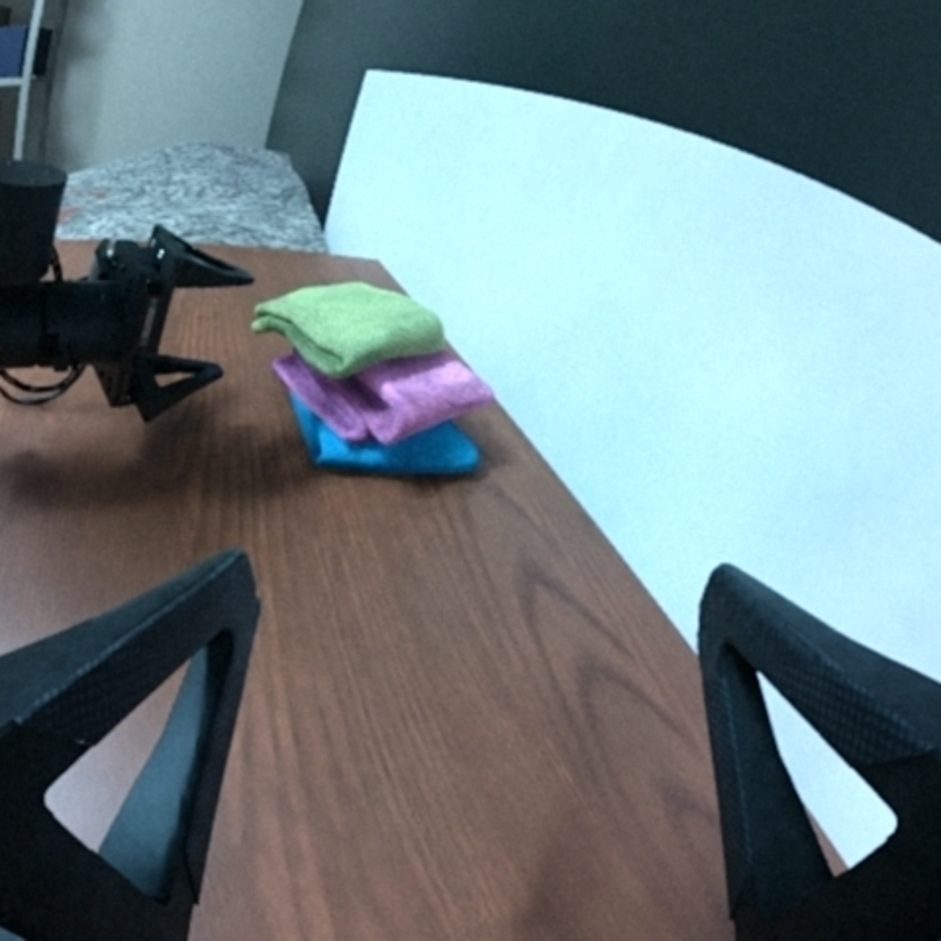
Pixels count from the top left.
What distance lies between the purple folded cloth at [353, 430] and the tips of the gripper? I need it in centimeters. Return JSON.
Answer:
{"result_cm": 36.4}
How far should the end effector advance along its axis to be level with the green folded cloth at [330, 332]? I need it in centimeters. Return JSON.
Answer:
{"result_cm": 34.2}
Does the TCP fall short of point [836, 295] after 40 cm along its heading? Return JSON.
Answer:
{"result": false}
If you want to line up with the green folded cloth at [330, 332], is it a left or a right move? Return JSON.
Answer:
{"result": "left"}
What move in the gripper's own frame would carry the fingertips to point [318, 804]? I need it in centimeters. Return JSON. Count left and down and forward as positive.
Answer:
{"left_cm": 7.7, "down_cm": 19.7, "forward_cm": 4.4}
Tool tip moves 50 cm along its heading. Still short of the blue folded cloth at [379, 457] afterwards? Return JSON.
Answer:
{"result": false}
